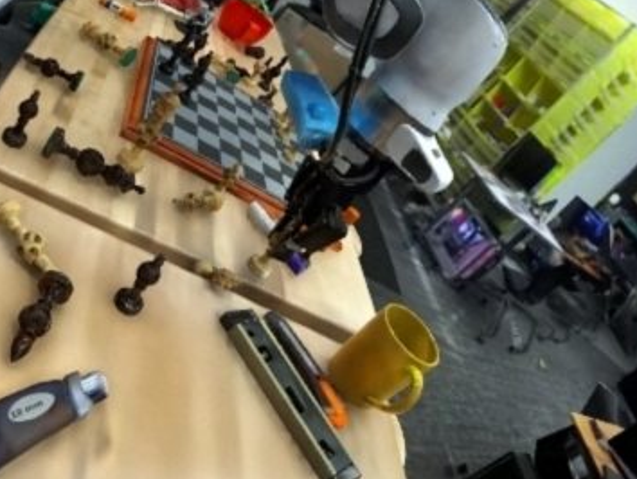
> Of the two, the yellow mug at (398,334) and pixel (2,353), which is closest to the camera?
Pixel (2,353) is the nearer one.
> Can you see whether pixel (305,433) or pixel (364,395) is farther from the camera?
Pixel (364,395) is deeper.
> Camera-to-pixel (166,359) range?
It's about 49.1 centimeters away.
> Let me know the depth of pixel (373,125).
Roughly 53.9 centimeters from the viewpoint.
> What is the depth value of pixel (373,81)?
I'd estimate 54.1 centimeters.
> Could you tell me how far apart pixel (74,461) and the yellow mug at (398,334) really are?
Around 41.8 centimeters, point to point.
> If I'm looking through this camera, how far away is pixel (74,461)?
Close to 35.6 centimeters.
